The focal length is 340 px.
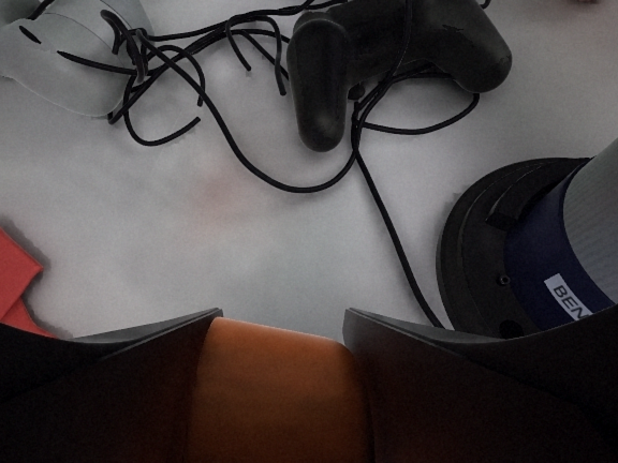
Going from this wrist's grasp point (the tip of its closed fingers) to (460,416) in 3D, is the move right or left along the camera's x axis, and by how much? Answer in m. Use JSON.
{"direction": "right", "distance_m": 0.030}

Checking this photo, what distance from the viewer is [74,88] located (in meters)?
0.23

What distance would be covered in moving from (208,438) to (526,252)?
170 mm

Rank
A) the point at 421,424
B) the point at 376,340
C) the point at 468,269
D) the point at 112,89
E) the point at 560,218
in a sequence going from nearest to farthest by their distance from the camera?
the point at 421,424 < the point at 376,340 < the point at 560,218 < the point at 468,269 < the point at 112,89

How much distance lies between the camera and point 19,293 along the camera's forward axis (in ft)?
0.66

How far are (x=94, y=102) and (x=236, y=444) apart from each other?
0.27 metres

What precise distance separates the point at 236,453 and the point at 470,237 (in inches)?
6.79

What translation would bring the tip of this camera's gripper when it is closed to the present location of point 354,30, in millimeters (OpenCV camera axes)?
(40, -168, 122)

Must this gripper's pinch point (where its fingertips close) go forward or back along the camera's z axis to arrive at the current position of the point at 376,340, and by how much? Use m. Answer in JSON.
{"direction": "back", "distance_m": 0.036}

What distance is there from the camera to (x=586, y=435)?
0.095ft

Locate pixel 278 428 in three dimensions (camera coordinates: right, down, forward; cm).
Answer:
(-0.7, 4.1, 7.1)

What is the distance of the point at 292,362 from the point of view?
0.270 ft

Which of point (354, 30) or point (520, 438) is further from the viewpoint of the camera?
point (354, 30)

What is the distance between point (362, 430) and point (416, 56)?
0.25 meters

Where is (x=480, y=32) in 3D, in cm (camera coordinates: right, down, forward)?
(11.3, -13.3, 24.0)

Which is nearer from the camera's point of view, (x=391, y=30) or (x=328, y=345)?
(x=328, y=345)

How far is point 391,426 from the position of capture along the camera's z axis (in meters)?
0.07

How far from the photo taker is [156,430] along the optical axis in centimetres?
5.9

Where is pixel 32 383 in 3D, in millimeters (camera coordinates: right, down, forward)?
(-27, 15, 31)

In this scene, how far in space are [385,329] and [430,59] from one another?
25.0cm

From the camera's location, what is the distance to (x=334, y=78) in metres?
0.22

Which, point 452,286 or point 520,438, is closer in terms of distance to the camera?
point 520,438

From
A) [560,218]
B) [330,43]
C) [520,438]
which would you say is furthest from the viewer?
[330,43]

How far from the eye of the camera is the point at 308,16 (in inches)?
9.55

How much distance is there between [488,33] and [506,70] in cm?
2.7

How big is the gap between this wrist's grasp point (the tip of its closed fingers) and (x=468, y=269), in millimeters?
120

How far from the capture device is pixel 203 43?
28.6 centimetres
